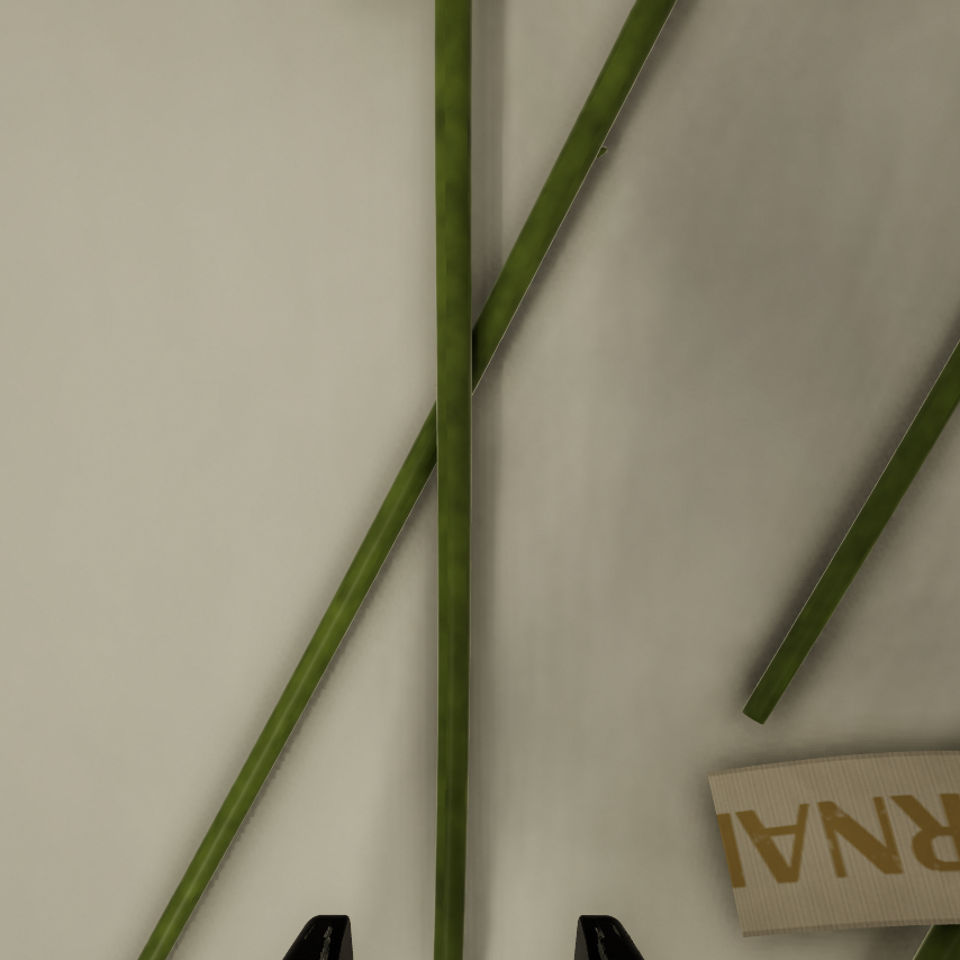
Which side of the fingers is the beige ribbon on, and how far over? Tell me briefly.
From here, 0.056m right.
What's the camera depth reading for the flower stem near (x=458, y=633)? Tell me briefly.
Roughly 0.123m.
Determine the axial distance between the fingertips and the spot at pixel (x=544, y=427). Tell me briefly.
Looks like 0.077m.
